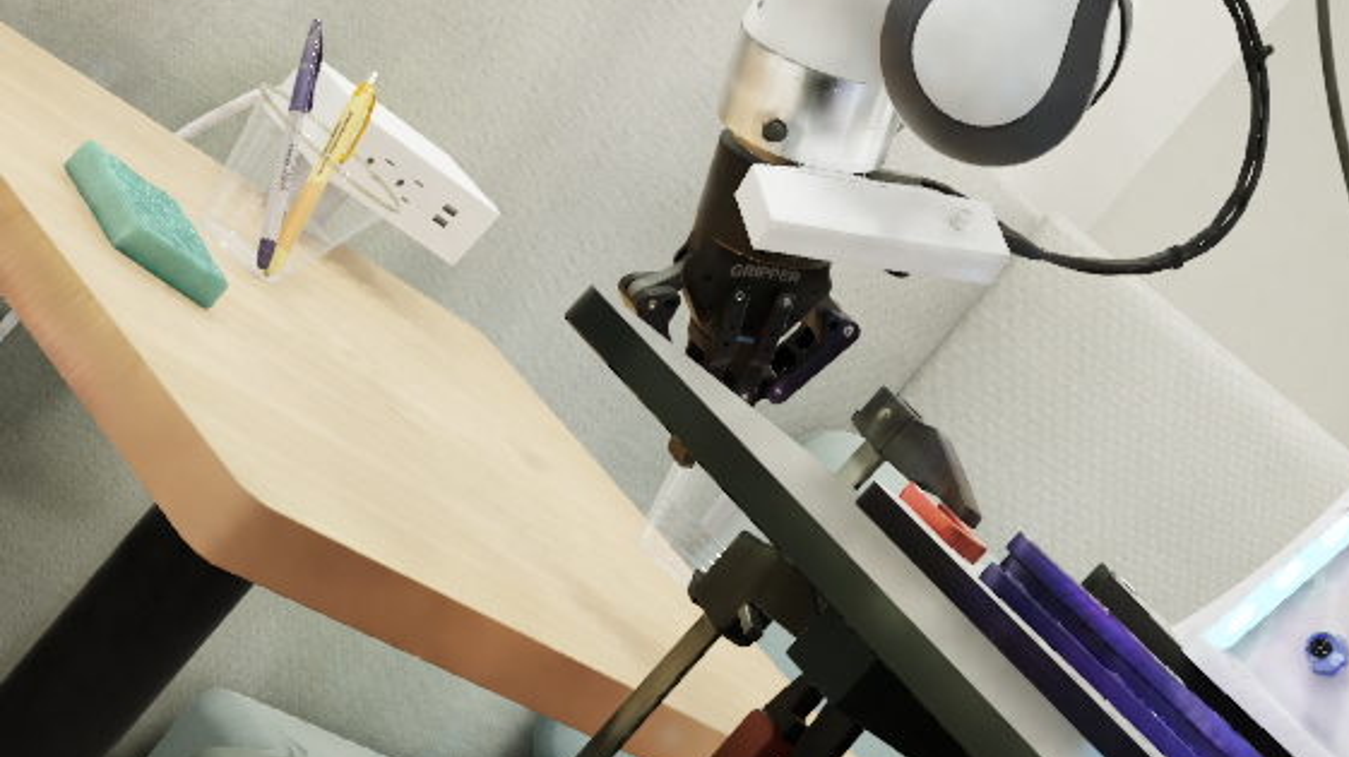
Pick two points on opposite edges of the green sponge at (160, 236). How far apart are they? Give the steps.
Actual size ≈ 9.8 cm
Edge pixels: (66, 161), (225, 288)
Apparent size = √((225 − 66)² + (288 − 161)²) = 203 px
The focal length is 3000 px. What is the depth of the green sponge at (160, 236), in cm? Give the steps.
Depth = focal length × actual size / apparent size = 3000 × 9.8 / 203 = 144.8 cm
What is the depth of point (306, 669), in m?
2.222
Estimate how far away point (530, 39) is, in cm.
196.9
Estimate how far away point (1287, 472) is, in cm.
232.0
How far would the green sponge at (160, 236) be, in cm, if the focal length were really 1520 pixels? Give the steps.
Depth = focal length × actual size / apparent size = 1520 × 9.8 / 203 = 73.4 cm
